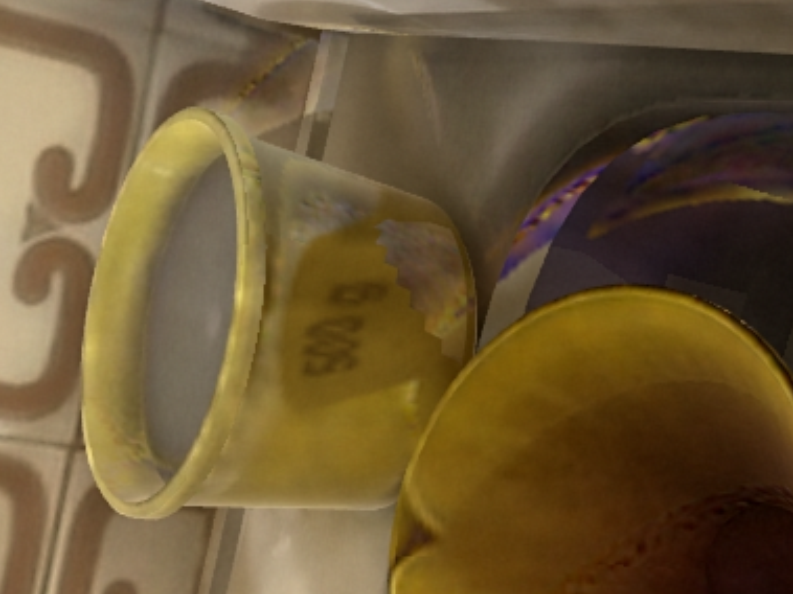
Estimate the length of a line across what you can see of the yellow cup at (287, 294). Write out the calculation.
Real size ≈ 10.1 cm
Edges: (198, 505), (341, 169)
Size in the image = √((341 - 198)² + (505 - 169)²) = 365 px
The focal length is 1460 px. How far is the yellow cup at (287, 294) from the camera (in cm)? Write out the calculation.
Distance = focal length · real size / size in the image = 1460 · 10.1 / 365 = 40.4 cm
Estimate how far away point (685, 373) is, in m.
0.35
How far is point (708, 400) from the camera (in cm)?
36.0
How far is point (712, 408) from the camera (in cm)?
36.2
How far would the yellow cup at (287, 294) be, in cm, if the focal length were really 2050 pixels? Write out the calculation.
Distance = focal length · real size / size in the image = 2050 · 10.1 / 365 = 56.7 cm
